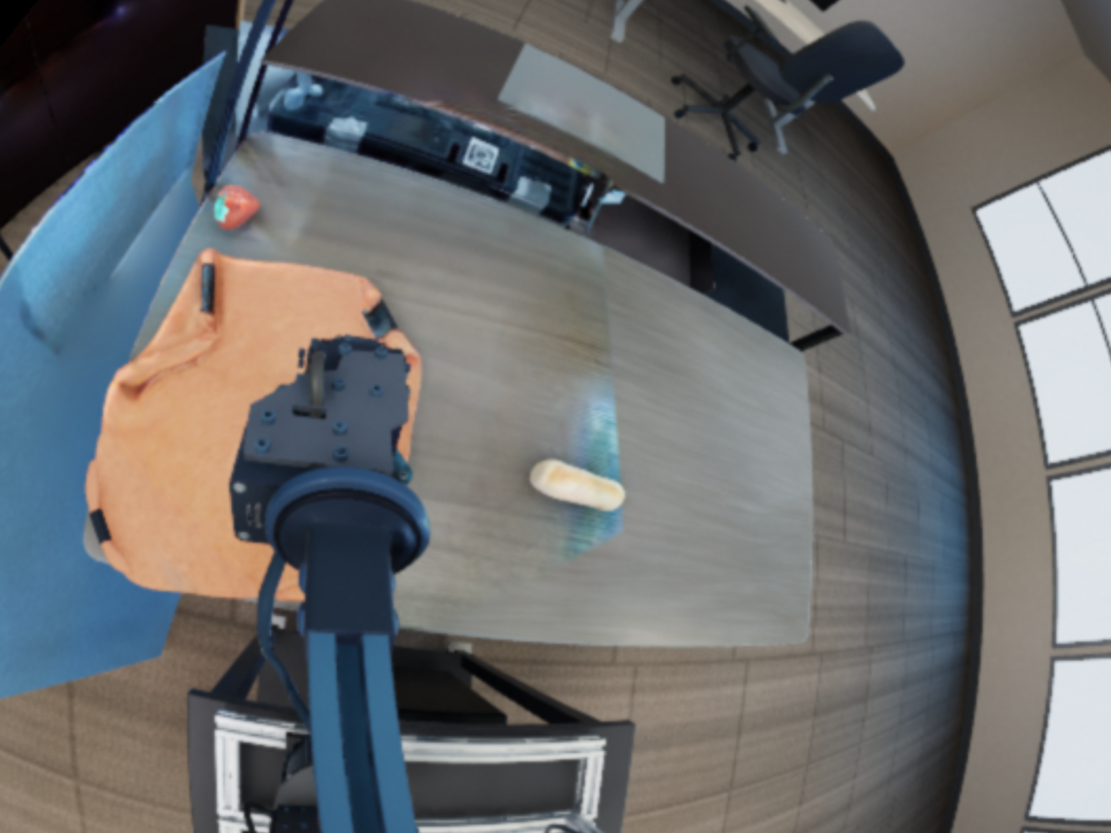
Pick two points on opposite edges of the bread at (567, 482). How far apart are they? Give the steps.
True size ≈ 9.0 cm
Opposite edges: (532, 470), (621, 502)
Size in pixels = √((621 − 532)² + (502 − 470)²) = 95 px
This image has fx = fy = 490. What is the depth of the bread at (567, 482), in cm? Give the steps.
Distance from the camera = focal length × true size ÷ size in pixels = 490 × 9.0 ÷ 95 = 46.4 cm
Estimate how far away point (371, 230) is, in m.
0.413
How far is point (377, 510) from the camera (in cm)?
12.3
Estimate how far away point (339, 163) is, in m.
0.404
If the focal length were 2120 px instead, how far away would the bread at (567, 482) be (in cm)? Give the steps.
Distance from the camera = focal length × true size ÷ size in pixels = 2120 × 9.0 ÷ 95 = 200.8 cm
